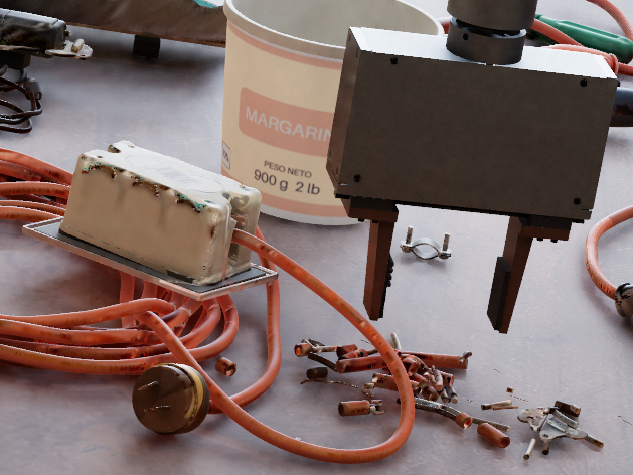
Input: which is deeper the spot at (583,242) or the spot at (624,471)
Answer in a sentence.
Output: Between the spot at (583,242) and the spot at (624,471), the greater distance from the camera belongs to the spot at (583,242).
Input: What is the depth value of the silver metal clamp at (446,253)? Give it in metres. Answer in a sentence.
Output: Looking through the camera, the silver metal clamp at (446,253) is about 2.26 metres away.
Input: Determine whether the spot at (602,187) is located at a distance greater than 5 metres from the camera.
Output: no
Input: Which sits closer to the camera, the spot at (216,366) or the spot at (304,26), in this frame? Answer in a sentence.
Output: Out of the spot at (216,366) and the spot at (304,26), closest to the camera is the spot at (216,366).
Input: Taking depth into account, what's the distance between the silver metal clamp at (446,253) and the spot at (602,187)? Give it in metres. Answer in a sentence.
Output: A string stretched from the silver metal clamp at (446,253) to the spot at (602,187) would measure 0.22 metres.
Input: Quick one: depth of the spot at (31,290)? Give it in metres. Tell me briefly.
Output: The depth of the spot at (31,290) is 2.11 metres.
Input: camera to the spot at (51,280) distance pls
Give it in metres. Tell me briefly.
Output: The spot at (51,280) is at a depth of 2.13 metres.
